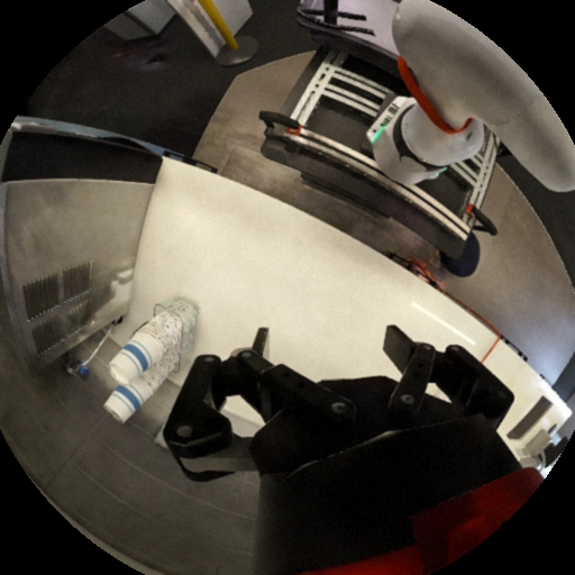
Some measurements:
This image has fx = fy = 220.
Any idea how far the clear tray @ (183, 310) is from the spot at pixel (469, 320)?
Approximately 33.4 in.
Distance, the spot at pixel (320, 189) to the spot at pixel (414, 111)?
Approximately 43.7 in.
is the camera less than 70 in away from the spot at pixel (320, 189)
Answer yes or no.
Yes.
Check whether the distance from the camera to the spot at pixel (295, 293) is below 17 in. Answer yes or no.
No.
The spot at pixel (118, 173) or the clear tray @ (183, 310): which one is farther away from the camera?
The clear tray @ (183, 310).
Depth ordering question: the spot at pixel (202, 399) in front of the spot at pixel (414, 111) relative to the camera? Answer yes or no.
Yes.
